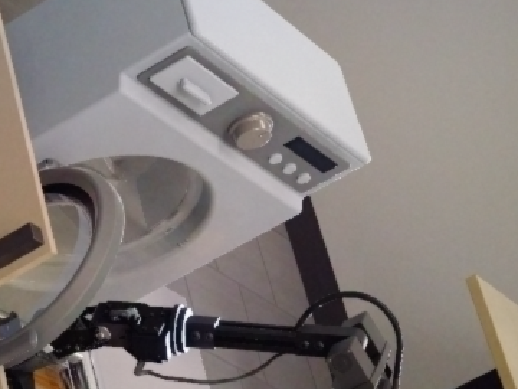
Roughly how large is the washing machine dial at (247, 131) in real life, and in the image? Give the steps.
True size ~ 4.9 cm
Endpoints: (229, 138), (273, 123)
Size in pixels = sqrt((273 - 229)**2 + (138 - 123)**2) = 46 px
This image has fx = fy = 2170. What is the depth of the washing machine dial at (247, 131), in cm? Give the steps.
Distance from the camera = focal length * true size / size in pixels = 2170 * 4.9 / 46 = 231.2 cm
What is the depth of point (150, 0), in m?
2.203
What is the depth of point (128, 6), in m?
2.217
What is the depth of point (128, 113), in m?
2.220
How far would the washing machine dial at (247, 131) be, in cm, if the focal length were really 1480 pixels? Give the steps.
Distance from the camera = focal length * true size / size in pixels = 1480 * 4.9 / 46 = 157.7 cm
